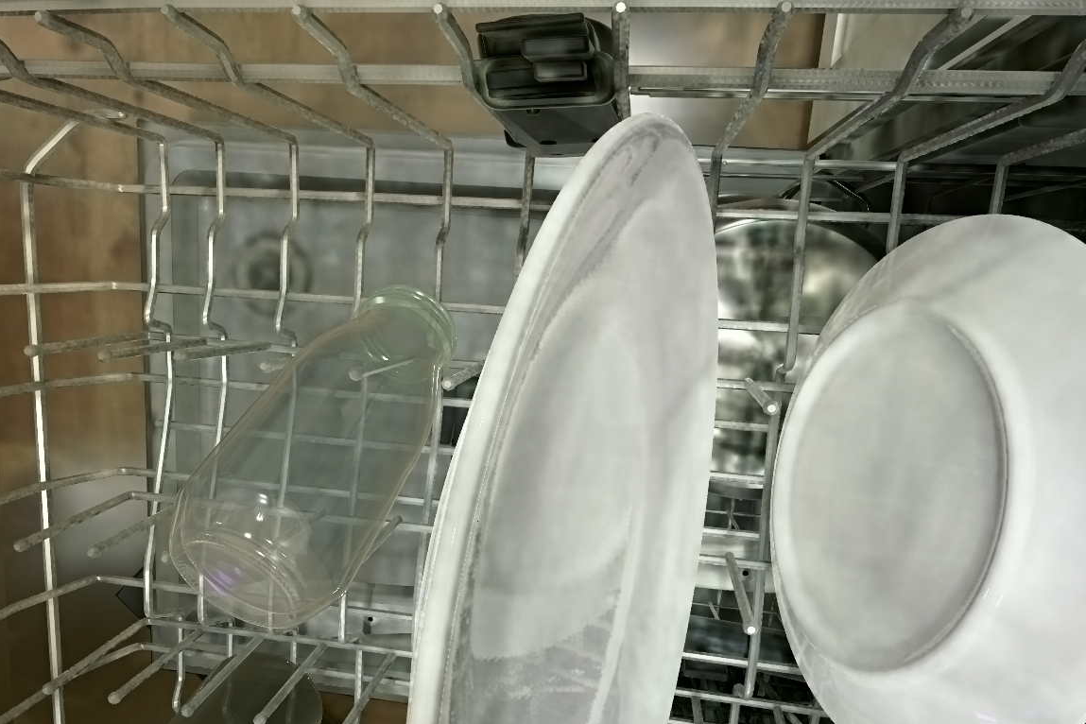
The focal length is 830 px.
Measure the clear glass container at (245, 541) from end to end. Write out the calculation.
True span ≈ 17.2 cm
Endpoints: (210, 602), (451, 317)
Span in the image = √((451 - 210)² + (602 - 317)²) = 373 px
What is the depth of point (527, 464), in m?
0.152
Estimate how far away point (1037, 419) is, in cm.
23.8
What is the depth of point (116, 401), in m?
1.123
